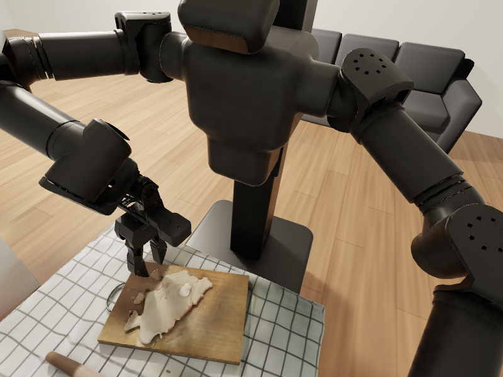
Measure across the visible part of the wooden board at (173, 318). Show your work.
Actual size ≈ 19.8 cm
Opposite edges: (168, 354), (182, 266)
Size in pixels = √((182 − 168)² + (354 − 266)²) = 89 px
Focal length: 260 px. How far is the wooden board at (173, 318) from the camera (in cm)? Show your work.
Distance from the camera = focal length × actual size ÷ size in pixels = 260 × 19.8 ÷ 89 = 57.8 cm
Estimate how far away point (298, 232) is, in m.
1.363
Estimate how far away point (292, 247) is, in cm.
129.0
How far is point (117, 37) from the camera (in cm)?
54.8
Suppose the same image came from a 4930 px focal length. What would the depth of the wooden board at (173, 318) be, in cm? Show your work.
Distance from the camera = focal length × actual size ÷ size in pixels = 4930 × 19.8 ÷ 89 = 1096.8 cm
